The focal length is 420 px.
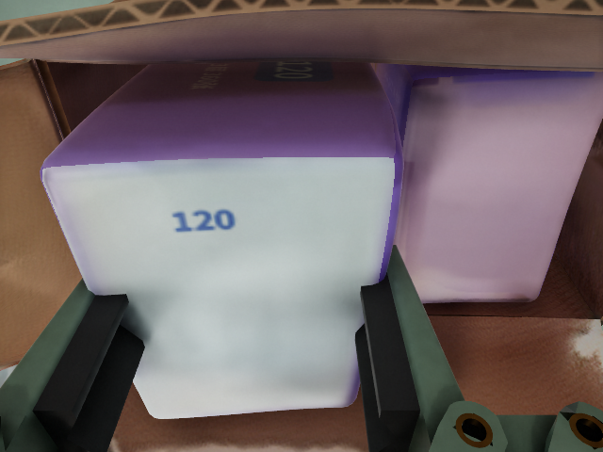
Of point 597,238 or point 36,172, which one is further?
point 597,238

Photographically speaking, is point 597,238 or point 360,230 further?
point 597,238

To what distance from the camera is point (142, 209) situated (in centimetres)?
9.1

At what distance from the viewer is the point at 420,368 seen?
0.086 m

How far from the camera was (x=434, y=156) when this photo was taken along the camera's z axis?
0.466 ft

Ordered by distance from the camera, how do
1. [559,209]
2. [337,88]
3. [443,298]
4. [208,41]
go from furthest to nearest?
[443,298] → [559,209] → [337,88] → [208,41]

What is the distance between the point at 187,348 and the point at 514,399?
0.426 feet

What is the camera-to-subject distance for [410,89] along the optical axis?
0.431 ft

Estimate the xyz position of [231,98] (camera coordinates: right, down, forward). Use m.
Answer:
(-0.018, -0.032, 0.106)

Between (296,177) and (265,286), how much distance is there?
0.108ft

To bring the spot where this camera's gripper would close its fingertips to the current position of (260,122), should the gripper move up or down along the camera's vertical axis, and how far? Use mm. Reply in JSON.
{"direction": "up", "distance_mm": 34}

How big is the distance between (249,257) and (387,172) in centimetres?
3.8

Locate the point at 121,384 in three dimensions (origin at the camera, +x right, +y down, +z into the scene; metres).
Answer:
(-0.045, 0.039, 0.103)

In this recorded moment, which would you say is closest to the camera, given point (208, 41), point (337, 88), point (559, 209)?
point (208, 41)

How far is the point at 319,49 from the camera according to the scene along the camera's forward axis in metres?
0.105

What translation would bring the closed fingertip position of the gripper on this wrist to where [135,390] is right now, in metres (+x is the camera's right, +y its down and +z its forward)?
(-0.052, 0.055, 0.037)

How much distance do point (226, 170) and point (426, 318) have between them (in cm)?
5.6

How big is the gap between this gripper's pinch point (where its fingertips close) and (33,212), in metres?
0.075

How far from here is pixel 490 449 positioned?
0.224ft

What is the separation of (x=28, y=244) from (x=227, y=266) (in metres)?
0.083

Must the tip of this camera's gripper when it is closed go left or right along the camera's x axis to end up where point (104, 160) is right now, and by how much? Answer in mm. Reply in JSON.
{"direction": "left", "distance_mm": 26}

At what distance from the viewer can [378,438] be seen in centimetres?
9.1

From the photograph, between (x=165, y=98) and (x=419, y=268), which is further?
(x=419, y=268)

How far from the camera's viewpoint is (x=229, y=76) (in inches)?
4.76

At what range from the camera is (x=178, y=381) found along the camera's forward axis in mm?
128

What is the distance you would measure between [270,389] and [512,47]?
0.116m

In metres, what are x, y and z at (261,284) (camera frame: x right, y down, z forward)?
(-0.010, 0.015, 0.106)
